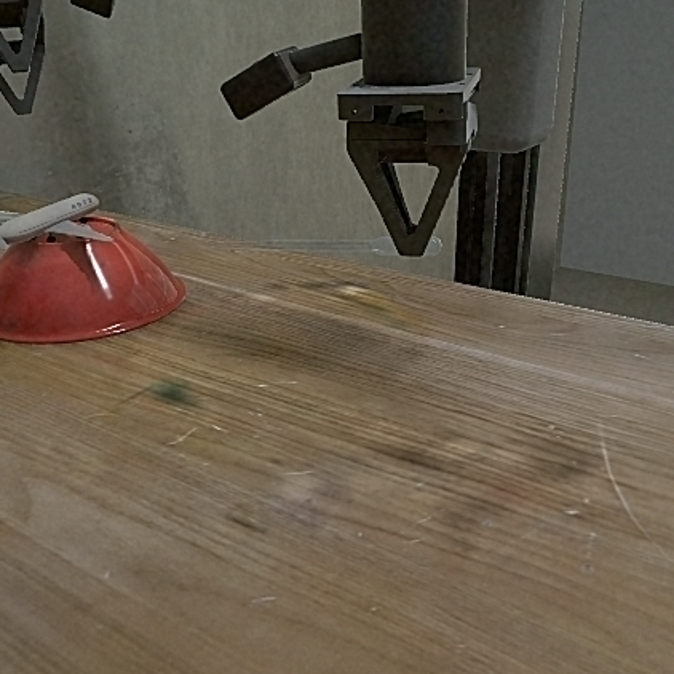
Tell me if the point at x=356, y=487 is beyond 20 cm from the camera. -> yes
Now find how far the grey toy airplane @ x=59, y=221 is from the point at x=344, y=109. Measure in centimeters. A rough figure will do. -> approx. 25 cm
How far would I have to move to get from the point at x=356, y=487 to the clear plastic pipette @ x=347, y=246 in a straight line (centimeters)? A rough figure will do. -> approx. 18 cm
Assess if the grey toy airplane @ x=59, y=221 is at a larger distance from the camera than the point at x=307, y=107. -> no
